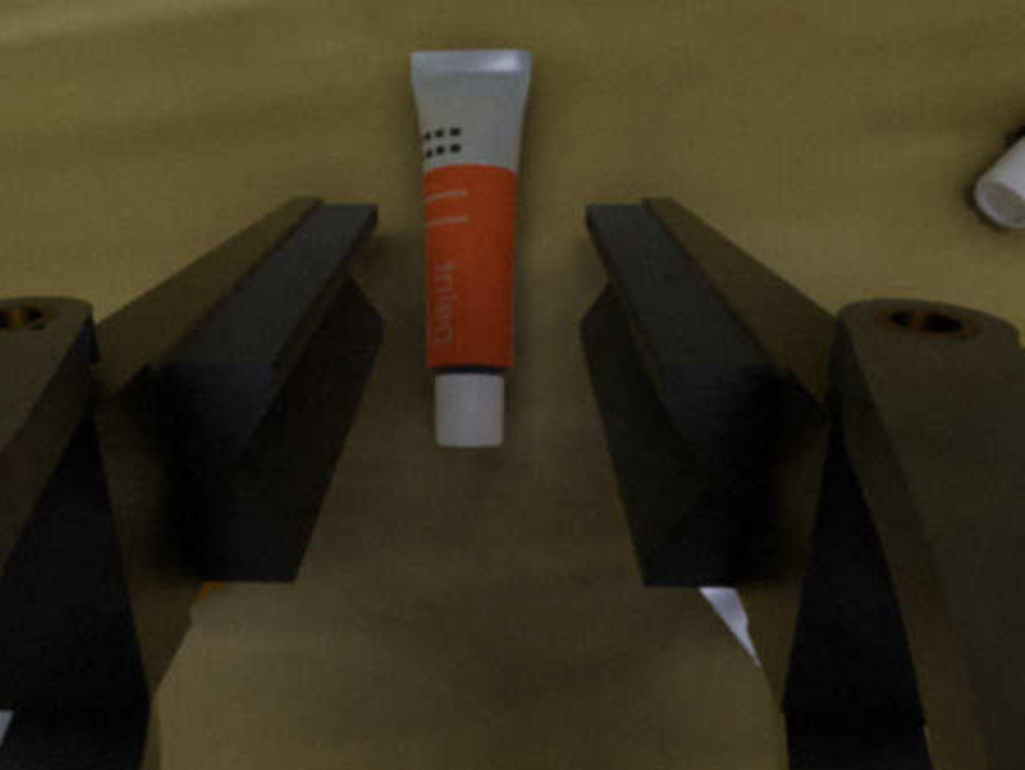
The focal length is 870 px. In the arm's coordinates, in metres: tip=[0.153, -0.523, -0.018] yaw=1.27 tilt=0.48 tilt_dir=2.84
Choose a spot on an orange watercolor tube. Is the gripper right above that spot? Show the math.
Orange watercolor tube: at (480, 158)
Where the gripper would land: (482, 287)
Error right in the picture ≈ 0.000 m
Error up in the picture ≈ 0.021 m
Picture right, in the arm's axes = (cos(yaw), sin(yaw)) = (cos(1.27), sin(1.27)) = (0.296, 0.955)
Picture up, in the arm's axes = (-sin(yaw), cos(yaw)) = (-0.955, 0.296)
Move = error right × picture right + error up × picture up = 0.000 × (0.296, 0.955) + 0.021 × (-0.955, 0.296) = (-0.020, 0.006) m
Goal = tip + move = (0.153, -0.523) + (-0.020, 0.006) = (0.133, -0.517) m
Length of the move = √((-0.020)² + 0.006²) = 0.021 m
Lined up (within 0.02 m)? 0.021 ≥ 0.02, so no
